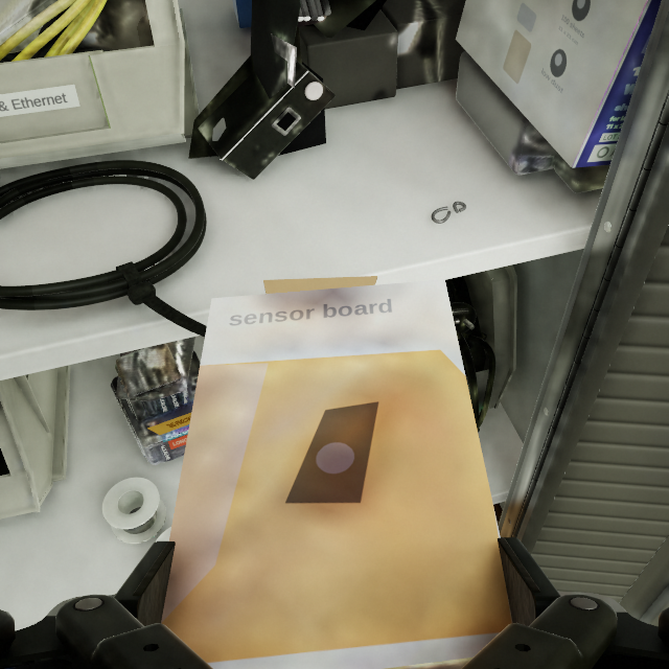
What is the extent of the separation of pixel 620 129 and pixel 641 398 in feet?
0.67

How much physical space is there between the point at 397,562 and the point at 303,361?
7.2 centimetres

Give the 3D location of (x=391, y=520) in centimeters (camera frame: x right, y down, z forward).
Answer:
(1.5, 4.8, 17.7)

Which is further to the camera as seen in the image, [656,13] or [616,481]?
[616,481]

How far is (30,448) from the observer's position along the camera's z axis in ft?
2.06

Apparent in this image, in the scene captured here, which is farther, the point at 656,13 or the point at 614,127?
the point at 614,127

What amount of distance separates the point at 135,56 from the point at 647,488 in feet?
1.64

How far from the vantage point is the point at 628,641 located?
12.7 cm

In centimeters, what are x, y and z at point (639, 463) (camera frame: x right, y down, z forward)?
(24.0, 10.2, 54.2)

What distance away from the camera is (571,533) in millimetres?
639

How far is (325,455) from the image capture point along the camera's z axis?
0.628 ft

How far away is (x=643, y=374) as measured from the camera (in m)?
0.46

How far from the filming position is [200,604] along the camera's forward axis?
162mm

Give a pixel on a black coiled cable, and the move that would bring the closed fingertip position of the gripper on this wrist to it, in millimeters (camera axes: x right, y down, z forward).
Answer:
[118,284], offset (-113, -88, 171)

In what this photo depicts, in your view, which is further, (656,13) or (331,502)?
(656,13)

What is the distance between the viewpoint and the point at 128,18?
466 mm

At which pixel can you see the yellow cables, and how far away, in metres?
(71, 38), 0.402 metres

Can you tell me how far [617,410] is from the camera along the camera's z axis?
49.5 cm

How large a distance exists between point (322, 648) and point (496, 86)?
1.273ft

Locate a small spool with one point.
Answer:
[118,493]
